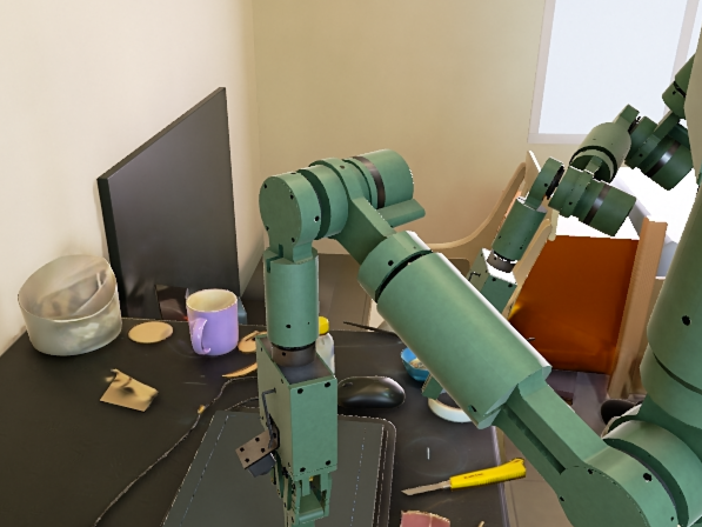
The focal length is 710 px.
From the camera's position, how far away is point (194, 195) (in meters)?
2.30

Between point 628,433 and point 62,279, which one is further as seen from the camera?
point 62,279

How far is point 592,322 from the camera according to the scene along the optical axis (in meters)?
2.53

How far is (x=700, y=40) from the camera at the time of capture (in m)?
0.76

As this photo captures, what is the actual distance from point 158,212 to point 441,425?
3.929 feet

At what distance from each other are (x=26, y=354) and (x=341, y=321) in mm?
1813

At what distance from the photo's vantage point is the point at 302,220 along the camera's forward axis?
1.687ft

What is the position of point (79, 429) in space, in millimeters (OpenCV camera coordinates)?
(-405, 248, 1019)

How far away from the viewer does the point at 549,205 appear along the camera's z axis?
3.008 feet

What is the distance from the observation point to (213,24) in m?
2.56

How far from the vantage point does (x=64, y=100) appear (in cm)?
146.8

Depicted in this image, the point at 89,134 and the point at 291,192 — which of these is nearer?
the point at 291,192

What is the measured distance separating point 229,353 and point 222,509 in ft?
1.44

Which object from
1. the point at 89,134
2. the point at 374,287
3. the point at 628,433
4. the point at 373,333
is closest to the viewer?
the point at 628,433

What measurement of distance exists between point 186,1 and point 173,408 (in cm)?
159.1

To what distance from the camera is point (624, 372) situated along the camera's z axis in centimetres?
240.8

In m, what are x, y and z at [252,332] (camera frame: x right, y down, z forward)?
(-0.183, 0.128, 1.295)

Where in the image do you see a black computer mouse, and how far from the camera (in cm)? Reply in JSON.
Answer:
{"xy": [358, 391], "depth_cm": 108.0}
